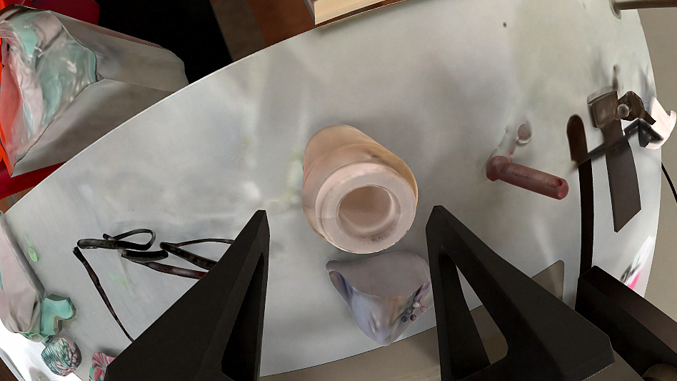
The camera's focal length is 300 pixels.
[INFO] the dark metal bobbin winder near [628, 190] forward separation from the gripper tips along the approach axis (cm): 6.4
[INFO] fingertip-to-beige thread cone near [366, 204] distance (cm): 0.9
[INFO] fingertips to the black looped strip near [203, 264] (cm): 9.9
[INFO] the point at [59, 46] distance (gripper tips) (cm): 36.3
[INFO] gap fingertips the point at [365, 279] (cm): 9.5
[INFO] jaw tip to the point at [618, 169] distance (cm): 30.1
